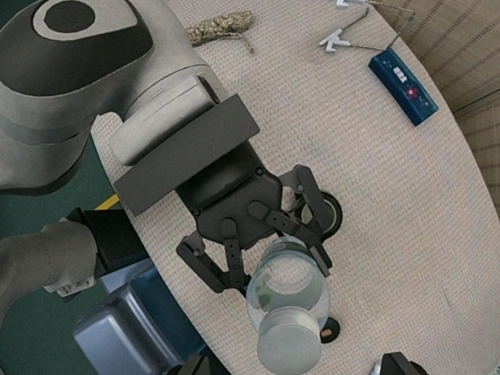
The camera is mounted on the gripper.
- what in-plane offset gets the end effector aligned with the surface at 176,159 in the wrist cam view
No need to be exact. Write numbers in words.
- six centimetres to the left, ten centimetres up
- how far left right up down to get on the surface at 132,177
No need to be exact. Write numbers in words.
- nine centimetres to the left, nine centimetres up
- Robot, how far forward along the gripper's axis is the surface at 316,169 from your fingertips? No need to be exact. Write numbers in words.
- forty centimetres
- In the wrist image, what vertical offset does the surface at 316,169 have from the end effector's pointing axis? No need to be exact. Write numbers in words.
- fifteen centimetres up
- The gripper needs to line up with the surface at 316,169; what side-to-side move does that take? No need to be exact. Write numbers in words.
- six centimetres to the right
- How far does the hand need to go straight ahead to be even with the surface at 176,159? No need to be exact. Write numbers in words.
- four centimetres
